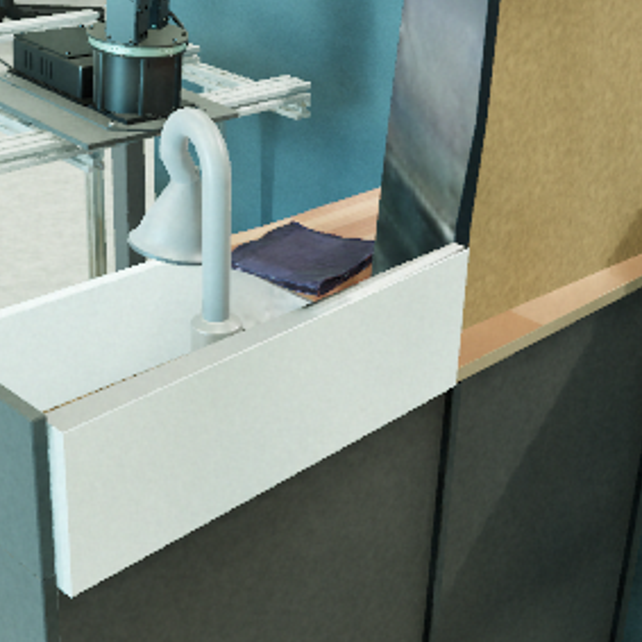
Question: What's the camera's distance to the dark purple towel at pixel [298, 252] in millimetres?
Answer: 1064

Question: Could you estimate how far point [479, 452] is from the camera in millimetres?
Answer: 985

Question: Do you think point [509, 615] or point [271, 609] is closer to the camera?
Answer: point [271, 609]

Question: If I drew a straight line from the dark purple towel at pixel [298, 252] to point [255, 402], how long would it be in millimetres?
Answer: 339

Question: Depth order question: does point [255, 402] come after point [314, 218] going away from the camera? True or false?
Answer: False

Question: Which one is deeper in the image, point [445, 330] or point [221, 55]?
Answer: point [221, 55]

